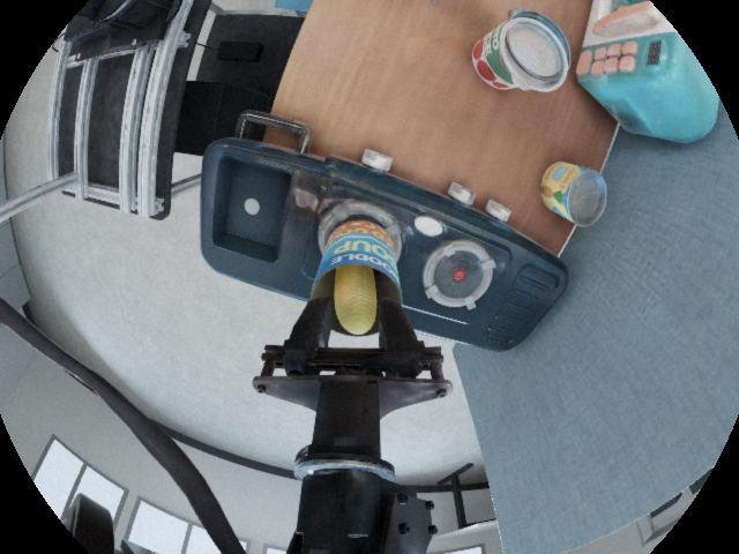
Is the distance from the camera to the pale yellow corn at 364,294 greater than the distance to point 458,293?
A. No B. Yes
A.
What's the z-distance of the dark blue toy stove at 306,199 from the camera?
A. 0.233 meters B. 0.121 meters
A.
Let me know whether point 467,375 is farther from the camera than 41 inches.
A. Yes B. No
B.
